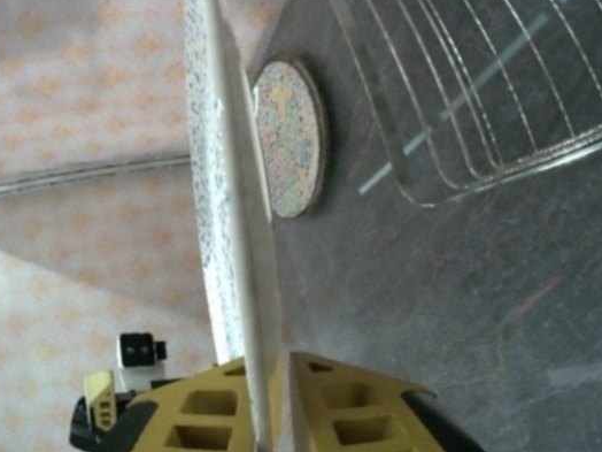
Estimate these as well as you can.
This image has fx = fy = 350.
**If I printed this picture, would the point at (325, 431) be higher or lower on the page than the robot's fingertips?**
lower

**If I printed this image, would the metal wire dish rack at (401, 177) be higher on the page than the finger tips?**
yes

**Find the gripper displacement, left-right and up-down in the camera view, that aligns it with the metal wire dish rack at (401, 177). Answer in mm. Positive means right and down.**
[+83, -17]

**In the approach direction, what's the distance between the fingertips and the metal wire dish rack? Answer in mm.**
129

